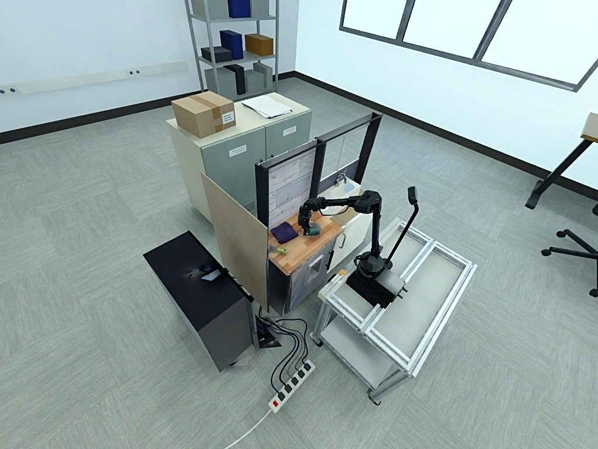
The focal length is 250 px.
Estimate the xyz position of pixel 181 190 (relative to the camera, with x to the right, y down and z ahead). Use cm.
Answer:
(-101.2, -29.5, 217.0)

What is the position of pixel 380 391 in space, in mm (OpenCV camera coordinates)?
(358, 733, 1104)

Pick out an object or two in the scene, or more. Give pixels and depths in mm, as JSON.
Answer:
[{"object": "purple folded towel", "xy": [284, 234], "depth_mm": 1205}]

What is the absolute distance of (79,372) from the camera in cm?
120.5

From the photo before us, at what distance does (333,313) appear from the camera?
1514 mm

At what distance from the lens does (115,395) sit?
1156mm

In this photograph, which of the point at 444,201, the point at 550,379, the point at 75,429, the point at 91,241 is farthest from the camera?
the point at 444,201

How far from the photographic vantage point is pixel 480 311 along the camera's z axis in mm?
1600

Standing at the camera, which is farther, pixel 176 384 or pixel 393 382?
pixel 176 384

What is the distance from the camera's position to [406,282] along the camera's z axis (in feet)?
3.600

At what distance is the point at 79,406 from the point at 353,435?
4.039 feet

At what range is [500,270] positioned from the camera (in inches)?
72.37

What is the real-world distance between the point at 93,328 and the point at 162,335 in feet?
1.209

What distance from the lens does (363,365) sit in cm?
115.2

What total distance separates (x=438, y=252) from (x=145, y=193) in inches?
86.31

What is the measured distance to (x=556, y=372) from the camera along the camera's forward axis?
4.526ft

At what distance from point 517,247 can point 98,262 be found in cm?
307.6

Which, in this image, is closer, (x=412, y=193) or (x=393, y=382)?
(x=412, y=193)
